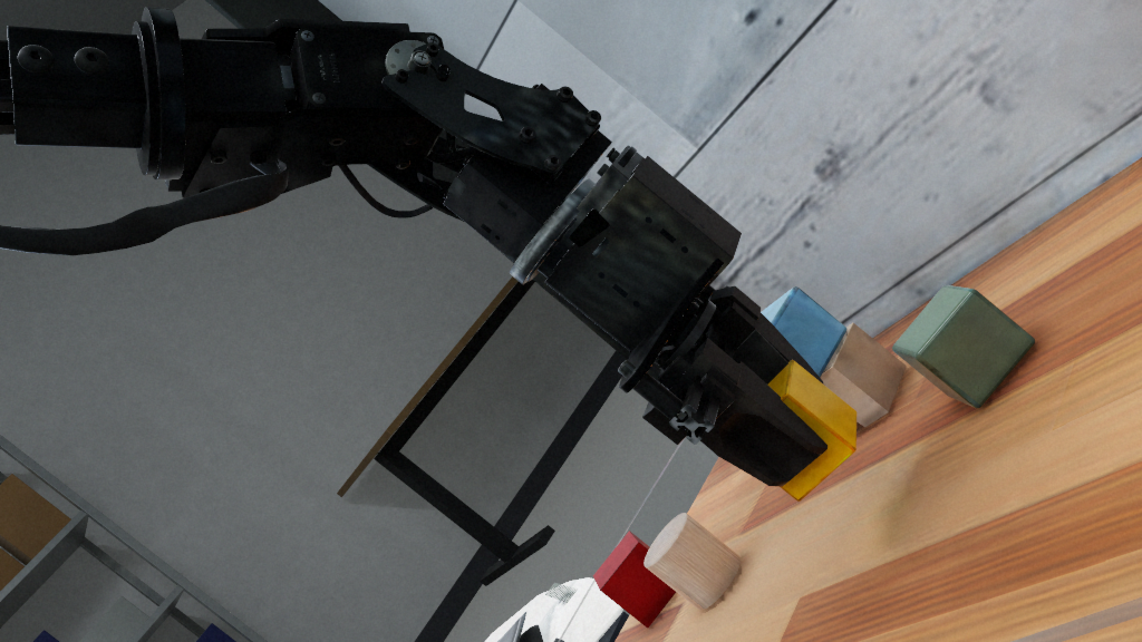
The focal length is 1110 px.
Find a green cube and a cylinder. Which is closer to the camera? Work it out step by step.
Green cube: pixel (971, 348), depth ≈ 37.0 cm
Cylinder: pixel (695, 558), depth ≈ 45.9 cm
Comparison: 37.0 < 45.9
Closer: green cube
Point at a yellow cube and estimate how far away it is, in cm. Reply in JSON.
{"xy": [794, 389], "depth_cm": 36.1}
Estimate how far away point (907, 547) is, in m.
0.35
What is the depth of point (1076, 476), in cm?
29.5
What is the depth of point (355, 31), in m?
0.34
